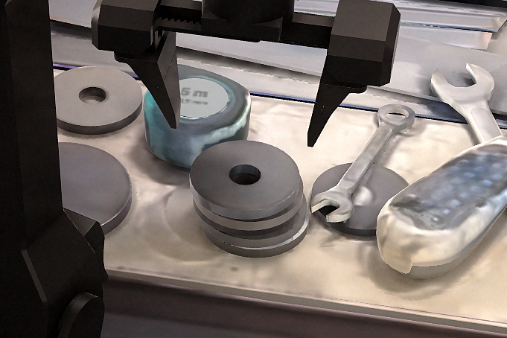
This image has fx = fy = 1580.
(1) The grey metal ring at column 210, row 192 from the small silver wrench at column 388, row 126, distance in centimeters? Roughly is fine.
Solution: approx. 18 cm
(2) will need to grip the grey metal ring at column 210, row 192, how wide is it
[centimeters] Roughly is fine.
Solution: approx. 7 cm
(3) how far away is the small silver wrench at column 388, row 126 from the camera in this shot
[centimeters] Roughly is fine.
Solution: approx. 116 cm
